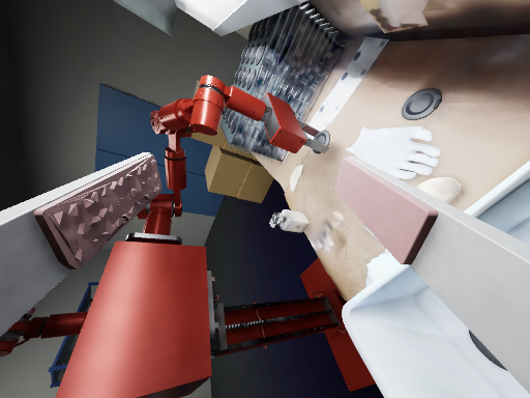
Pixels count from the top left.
[request] Guess how far the cream half disc at (x=294, y=180) is from the lens. [centimetres]
[reply] 68.6 centimeters
[request] how far is the dark round container at (x=427, y=98) from the dispenser bottle at (x=285, y=219) in real life
[centimetres]
[reply] 41.7 centimeters
[request] The dispenser bottle at (x=285, y=219) width (centimetres)?
[reply] 6.6 centimeters
[request] Tell me the distance between the camera and the white cotton glove at (x=389, y=158). [centimetres]
[reply] 40.9 centimeters
[request] Please, the length of the dispenser bottle at (x=285, y=219) (centimetres)?
[reply] 12.0 centimeters
